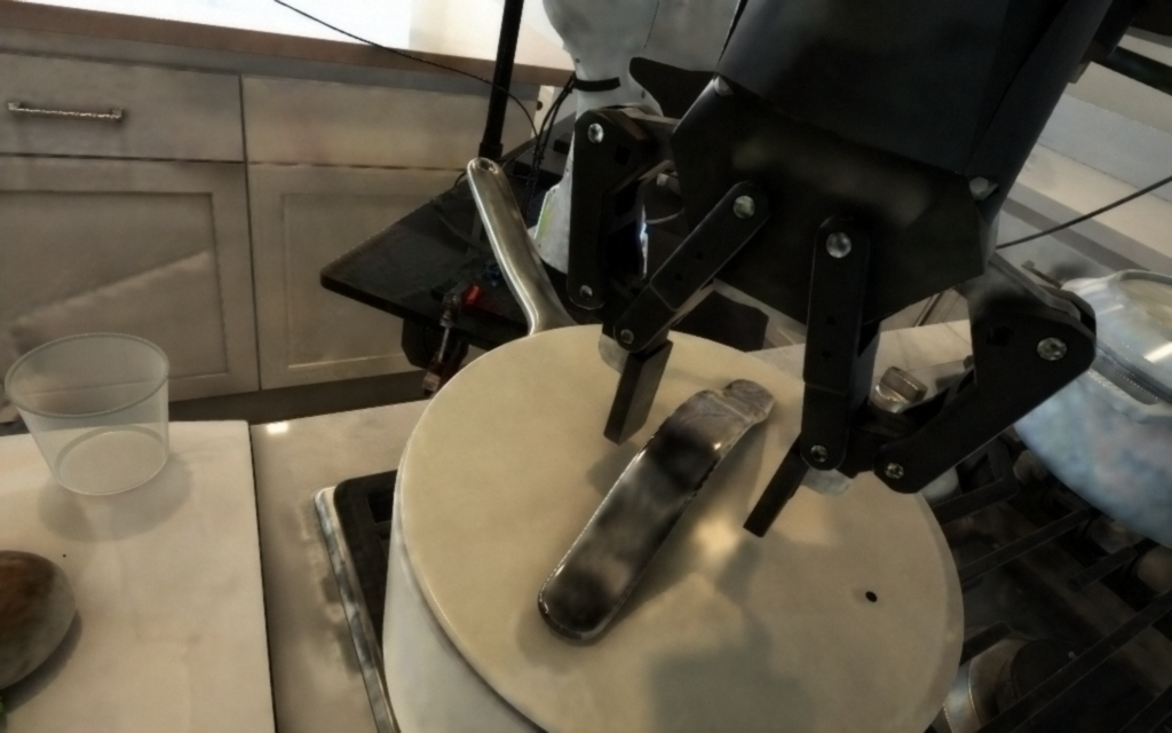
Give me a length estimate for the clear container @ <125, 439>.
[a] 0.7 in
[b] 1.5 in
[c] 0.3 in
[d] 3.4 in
d
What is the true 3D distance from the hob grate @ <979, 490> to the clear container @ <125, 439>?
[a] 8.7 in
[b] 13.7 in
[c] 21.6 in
c
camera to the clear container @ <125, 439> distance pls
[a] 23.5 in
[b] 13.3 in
b
